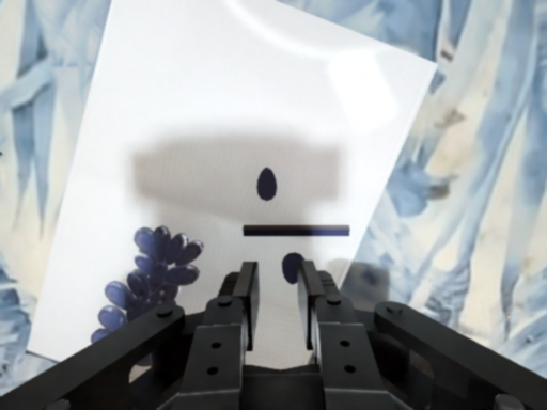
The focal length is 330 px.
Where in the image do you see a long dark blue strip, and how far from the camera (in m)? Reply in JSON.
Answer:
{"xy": [263, 229], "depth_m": 0.162}

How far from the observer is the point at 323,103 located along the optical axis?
0.511 feet

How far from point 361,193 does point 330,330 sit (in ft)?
0.30

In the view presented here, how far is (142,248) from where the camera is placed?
16.5cm

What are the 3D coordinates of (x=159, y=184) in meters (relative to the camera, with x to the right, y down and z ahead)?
(-0.056, -0.010, 0.163)

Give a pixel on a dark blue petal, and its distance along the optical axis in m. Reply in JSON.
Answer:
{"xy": [266, 180], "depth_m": 0.158}

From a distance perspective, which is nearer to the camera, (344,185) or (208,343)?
(208,343)

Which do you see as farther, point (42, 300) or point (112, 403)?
point (42, 300)

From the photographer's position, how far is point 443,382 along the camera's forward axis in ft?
0.28

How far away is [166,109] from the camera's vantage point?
157mm

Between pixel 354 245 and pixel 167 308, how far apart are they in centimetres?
9.8

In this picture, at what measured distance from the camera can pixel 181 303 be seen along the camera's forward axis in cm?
17.6

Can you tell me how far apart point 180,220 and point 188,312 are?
1.97 inches

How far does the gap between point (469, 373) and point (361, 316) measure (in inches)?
1.45

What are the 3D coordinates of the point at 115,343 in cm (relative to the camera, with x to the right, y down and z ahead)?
(-4.3, 3.7, 9.1)

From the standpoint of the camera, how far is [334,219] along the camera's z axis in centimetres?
16.6

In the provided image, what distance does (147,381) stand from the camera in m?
0.10

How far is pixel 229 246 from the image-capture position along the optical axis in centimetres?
16.9

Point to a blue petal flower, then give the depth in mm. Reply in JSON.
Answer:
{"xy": [154, 265], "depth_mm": 166}
